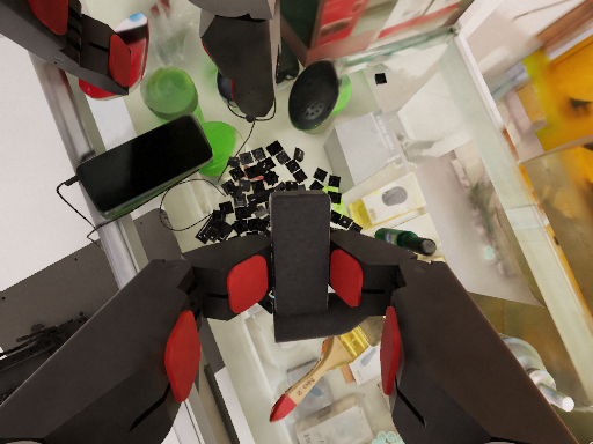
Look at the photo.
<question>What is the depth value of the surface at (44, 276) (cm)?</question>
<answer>68.2</answer>
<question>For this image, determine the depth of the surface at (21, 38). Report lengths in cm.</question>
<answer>15.0</answer>
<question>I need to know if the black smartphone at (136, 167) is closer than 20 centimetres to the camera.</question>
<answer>no</answer>
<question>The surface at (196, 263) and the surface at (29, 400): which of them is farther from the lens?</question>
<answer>surface at (196, 263)</answer>
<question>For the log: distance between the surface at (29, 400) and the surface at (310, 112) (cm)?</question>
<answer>38.1</answer>
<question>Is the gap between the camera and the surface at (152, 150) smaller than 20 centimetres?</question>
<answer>no</answer>
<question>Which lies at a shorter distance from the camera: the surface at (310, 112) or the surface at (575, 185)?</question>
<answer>surface at (310, 112)</answer>
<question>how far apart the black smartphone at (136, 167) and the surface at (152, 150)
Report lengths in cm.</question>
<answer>3.1</answer>
